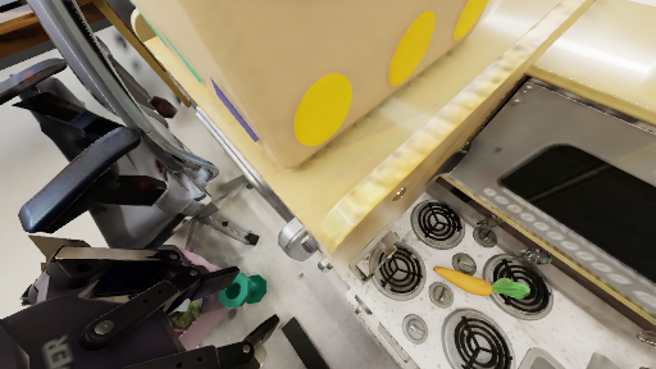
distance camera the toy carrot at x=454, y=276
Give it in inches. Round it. 17 inches, roughly.
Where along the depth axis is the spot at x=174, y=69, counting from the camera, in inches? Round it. I'd estimate 6 inches.
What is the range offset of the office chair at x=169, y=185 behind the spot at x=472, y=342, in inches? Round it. 11 inches more distance.
